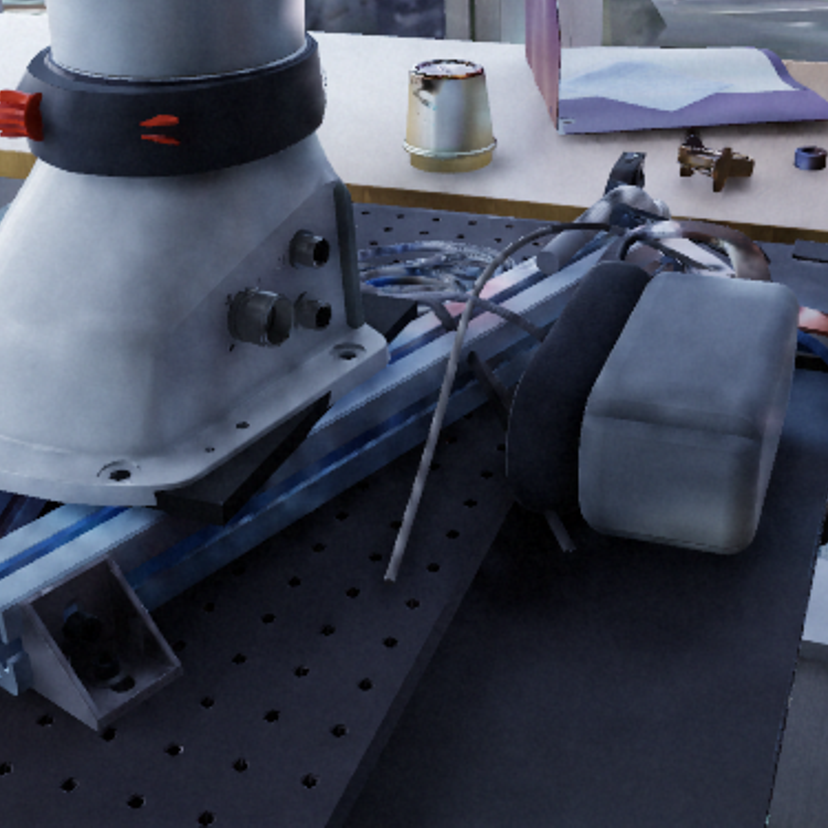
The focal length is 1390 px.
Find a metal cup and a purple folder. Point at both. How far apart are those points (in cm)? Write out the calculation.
Metal cup: at (438, 131), depth ≈ 104.8 cm
Purple folder: at (773, 93), depth ≈ 121.0 cm
Difference across the image ≈ 30.0 cm
Depth difference = 121.0 - 104.8 = 16.2 cm
Distance = √(difference across the image² + depth difference²) = √(30.0² + 16.2²) = 34.1 cm
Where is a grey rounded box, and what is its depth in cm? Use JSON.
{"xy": [709, 361], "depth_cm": 59.0}
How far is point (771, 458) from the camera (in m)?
0.62
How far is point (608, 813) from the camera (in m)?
0.46
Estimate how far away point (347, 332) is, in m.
0.65
